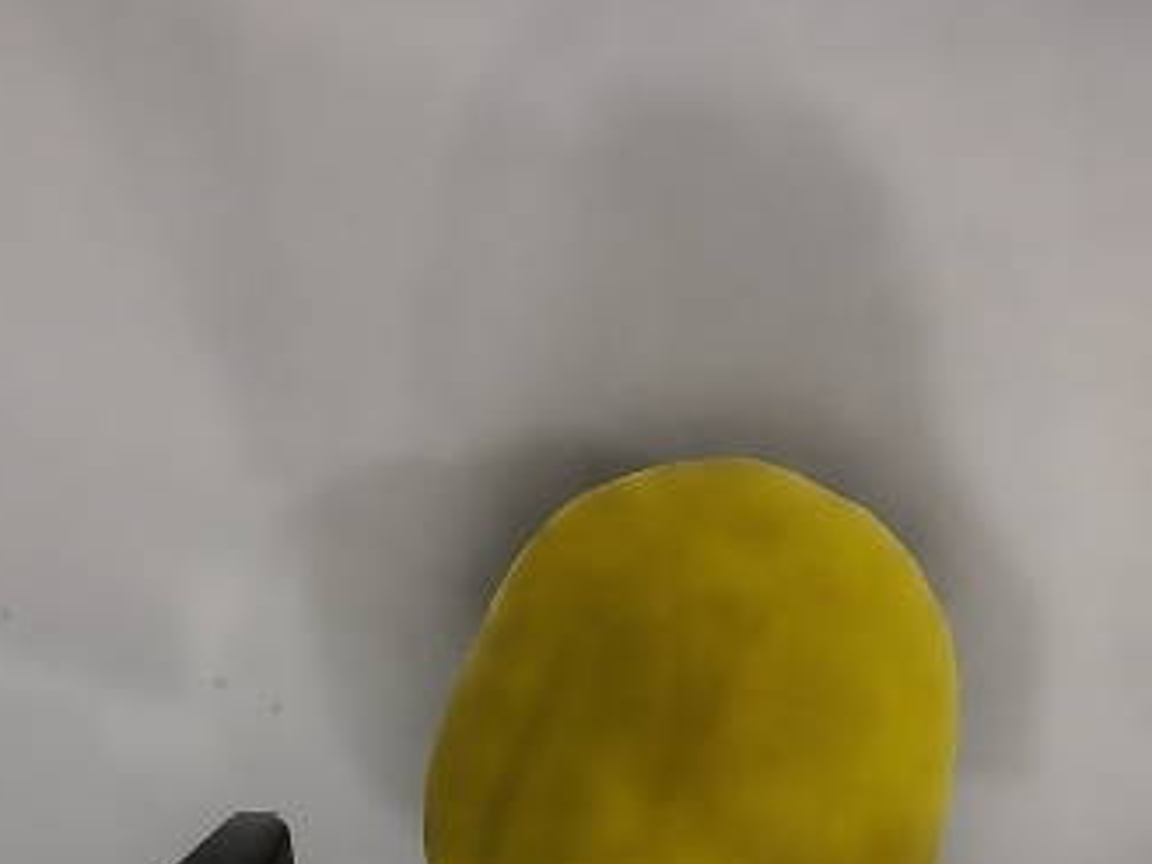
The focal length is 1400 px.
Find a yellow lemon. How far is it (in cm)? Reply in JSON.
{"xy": [607, 841], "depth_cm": 10.6}
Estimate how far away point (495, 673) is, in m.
0.12
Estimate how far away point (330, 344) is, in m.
0.14
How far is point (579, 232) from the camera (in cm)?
13.4
